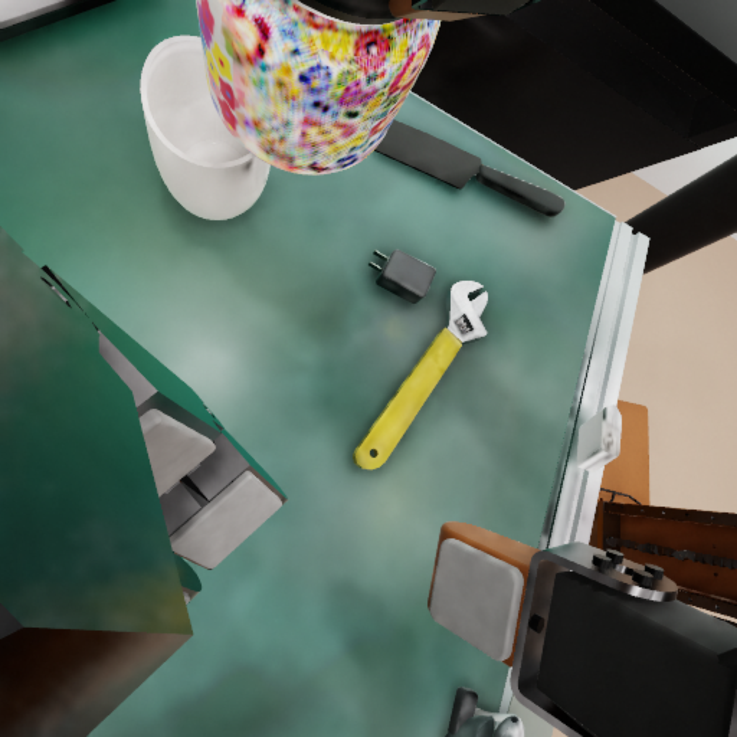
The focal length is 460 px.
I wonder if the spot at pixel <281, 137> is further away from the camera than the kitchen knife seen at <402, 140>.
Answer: nope
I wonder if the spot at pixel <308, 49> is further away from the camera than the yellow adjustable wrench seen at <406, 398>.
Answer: nope
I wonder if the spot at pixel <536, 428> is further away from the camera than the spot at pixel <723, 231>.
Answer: nope
